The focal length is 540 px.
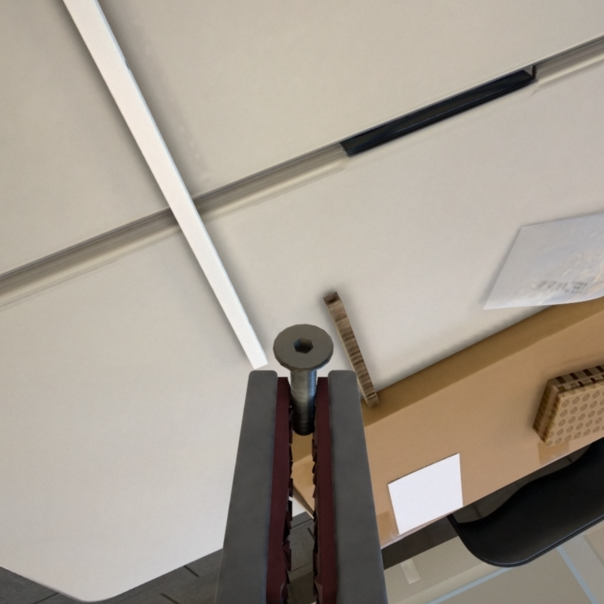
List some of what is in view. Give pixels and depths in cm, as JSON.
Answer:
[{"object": "square patterned cardboard", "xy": [582, 412], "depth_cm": 71.1}, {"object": "cardboard spacer block", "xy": [586, 376], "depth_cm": 70.4}, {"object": "cardboard strip", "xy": [369, 397], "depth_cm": 65.3}, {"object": "metal screw", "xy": [303, 356], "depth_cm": 9.1}, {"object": "translucent plastic bag", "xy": [562, 264], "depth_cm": 58.6}, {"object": "white paper sheet", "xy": [442, 493], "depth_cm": 80.2}]

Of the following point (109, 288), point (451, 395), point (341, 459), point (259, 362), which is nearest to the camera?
point (341, 459)

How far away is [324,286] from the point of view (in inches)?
20.48

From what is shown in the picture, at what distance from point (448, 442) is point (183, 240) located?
477 millimetres

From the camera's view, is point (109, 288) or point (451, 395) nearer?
point (109, 288)

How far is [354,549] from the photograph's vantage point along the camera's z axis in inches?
3.07

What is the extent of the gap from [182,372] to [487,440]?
1.467 feet

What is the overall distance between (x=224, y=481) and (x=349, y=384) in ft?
2.156

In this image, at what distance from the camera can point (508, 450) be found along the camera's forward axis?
78.6 centimetres

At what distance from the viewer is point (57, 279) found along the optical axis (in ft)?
1.374

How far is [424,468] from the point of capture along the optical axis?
74.7cm

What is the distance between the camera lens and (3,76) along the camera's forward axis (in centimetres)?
31.2

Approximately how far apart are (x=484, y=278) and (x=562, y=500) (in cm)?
98.5

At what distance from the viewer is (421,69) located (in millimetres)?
395

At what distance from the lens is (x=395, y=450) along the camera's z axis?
0.702 m

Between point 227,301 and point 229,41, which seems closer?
point 229,41

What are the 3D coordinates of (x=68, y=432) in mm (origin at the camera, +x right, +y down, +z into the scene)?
(-232, 130, 546)

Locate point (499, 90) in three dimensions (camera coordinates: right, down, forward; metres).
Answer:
(0.161, -0.172, 0.436)
